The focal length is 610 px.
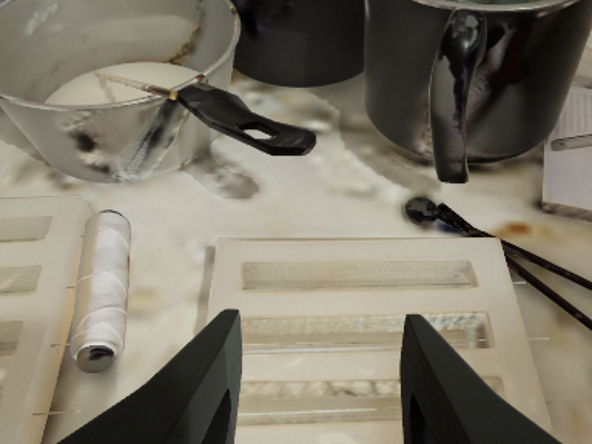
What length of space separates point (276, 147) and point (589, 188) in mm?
242

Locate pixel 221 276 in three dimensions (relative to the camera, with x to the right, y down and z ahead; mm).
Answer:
(-43, 32, 353)

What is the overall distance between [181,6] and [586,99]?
1.143 feet

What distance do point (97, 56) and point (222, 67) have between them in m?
0.17

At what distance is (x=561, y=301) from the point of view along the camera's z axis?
355mm

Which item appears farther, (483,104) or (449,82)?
(483,104)

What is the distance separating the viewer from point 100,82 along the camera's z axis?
0.52 m

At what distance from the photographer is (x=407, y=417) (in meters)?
0.11

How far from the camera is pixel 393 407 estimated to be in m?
0.30

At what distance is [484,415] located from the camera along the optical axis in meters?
0.07

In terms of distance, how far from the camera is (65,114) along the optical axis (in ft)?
1.25

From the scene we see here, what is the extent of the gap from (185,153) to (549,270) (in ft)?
0.87

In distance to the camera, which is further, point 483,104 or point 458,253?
point 483,104

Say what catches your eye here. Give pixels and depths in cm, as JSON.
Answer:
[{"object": "white thread spool", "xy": [104, 258], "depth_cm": 36.4}]

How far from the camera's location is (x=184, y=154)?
0.45 meters

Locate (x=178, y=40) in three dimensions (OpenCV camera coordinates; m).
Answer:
(-0.101, -0.156, 0.527)

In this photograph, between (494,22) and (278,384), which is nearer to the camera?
(278,384)

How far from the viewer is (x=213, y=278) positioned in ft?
1.15
